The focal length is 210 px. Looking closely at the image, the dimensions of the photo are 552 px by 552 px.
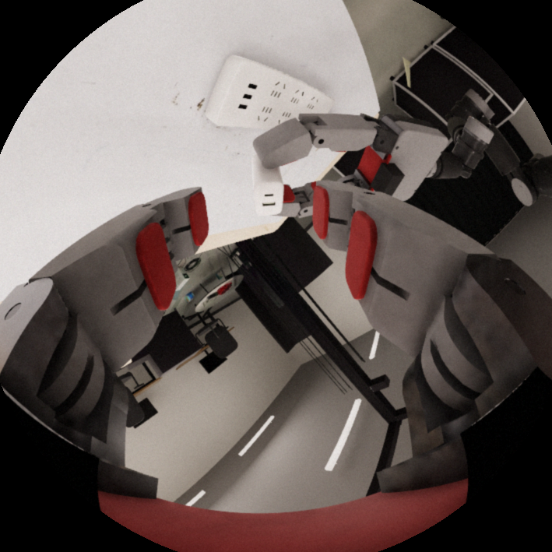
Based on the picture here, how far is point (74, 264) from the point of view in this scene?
34 millimetres

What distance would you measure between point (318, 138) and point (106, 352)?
7.93 inches

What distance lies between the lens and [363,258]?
0.063m

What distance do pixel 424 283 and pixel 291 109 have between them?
0.297 m

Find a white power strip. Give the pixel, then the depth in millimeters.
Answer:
(242, 81), 144 millimeters

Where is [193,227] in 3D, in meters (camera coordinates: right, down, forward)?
(-0.046, -0.027, 0.107)

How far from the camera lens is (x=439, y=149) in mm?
187

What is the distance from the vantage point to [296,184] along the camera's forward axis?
1.759ft

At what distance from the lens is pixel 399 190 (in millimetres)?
263

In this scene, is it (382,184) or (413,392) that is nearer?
(413,392)

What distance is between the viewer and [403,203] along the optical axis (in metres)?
0.070

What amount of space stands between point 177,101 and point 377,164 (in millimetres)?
248

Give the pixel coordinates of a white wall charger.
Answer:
[268,190]

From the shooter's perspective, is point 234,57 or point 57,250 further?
point 57,250

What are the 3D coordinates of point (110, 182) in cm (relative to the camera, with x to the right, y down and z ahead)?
(-19.2, -10.6, 16.8)

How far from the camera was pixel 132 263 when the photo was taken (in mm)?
52

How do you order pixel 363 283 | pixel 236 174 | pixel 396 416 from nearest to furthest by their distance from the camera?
pixel 363 283 < pixel 236 174 < pixel 396 416

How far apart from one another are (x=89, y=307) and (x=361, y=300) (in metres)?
0.087

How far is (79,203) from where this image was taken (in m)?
0.151
